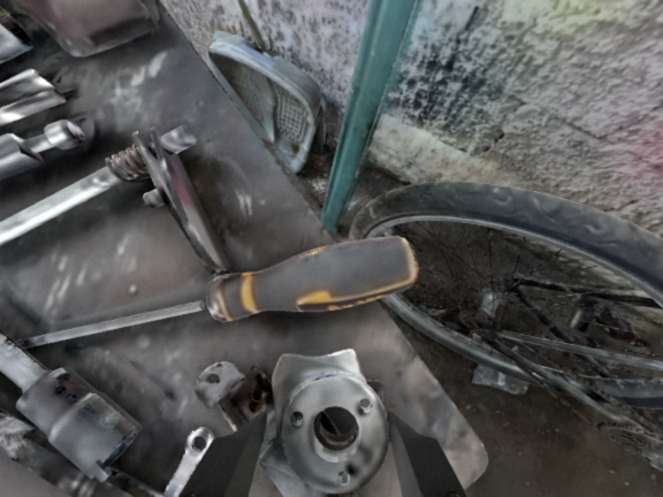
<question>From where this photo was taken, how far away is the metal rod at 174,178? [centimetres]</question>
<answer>Around 16.4 centimetres.</answer>
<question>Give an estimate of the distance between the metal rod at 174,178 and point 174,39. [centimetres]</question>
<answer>Around 11.0 centimetres.</answer>
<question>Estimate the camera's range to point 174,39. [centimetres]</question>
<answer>Around 20.2 centimetres.</answer>
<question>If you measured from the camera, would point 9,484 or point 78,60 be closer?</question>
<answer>Point 9,484.</answer>
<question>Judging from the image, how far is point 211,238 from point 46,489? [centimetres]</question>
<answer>Around 16.6 centimetres.</answer>
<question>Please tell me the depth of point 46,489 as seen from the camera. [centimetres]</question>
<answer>Around 16.8 centimetres.</answer>
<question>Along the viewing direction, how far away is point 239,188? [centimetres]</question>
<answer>Around 19.0 centimetres.</answer>
